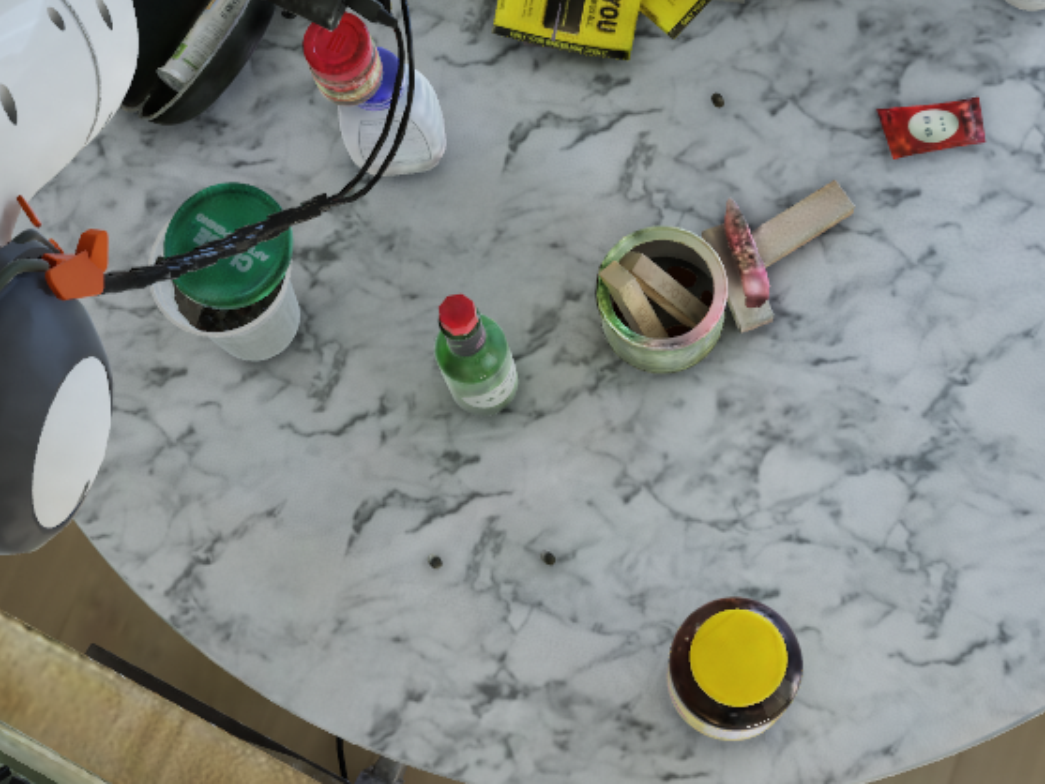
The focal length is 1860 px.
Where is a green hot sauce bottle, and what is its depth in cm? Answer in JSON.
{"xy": [488, 383], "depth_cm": 122.6}
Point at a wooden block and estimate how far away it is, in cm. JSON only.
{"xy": [777, 242], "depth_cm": 129.5}
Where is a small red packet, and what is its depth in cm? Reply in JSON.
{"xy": [910, 141], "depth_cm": 131.0}
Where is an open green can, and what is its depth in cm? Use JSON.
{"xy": [646, 241], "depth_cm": 126.1}
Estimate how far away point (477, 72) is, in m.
1.372
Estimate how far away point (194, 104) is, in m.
1.348
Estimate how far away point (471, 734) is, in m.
1.251
